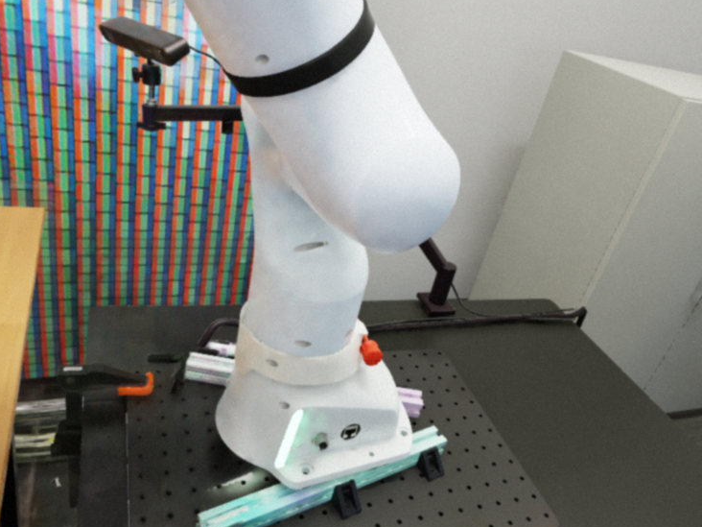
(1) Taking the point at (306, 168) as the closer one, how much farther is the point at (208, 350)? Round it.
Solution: 0.32m.
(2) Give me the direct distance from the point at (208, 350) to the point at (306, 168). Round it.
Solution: 0.40m.
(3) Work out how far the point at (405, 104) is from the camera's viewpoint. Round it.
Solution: 0.40m.
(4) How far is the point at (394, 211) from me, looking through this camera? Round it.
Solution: 0.39m.
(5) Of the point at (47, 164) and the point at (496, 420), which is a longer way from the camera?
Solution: The point at (47, 164).
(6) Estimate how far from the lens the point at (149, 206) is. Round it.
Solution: 1.31m.
